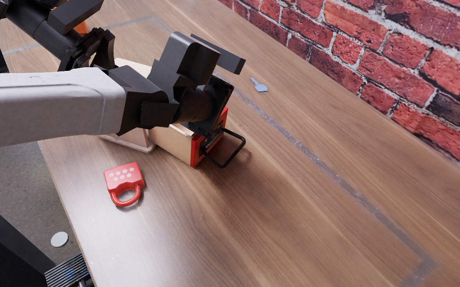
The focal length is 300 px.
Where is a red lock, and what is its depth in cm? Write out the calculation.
Position in the image: (129, 178)
Edges: (108, 190), (142, 179)
Size in pixels = √((142 - 108)² + (190 - 179)²) = 36 px
Real size ≈ 6.4 cm
Depth = focal length × real size / size in pixels = 300 × 6.4 / 36 = 53.3 cm
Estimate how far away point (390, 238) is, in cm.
54.0
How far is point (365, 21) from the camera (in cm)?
71.2
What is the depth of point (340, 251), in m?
0.519
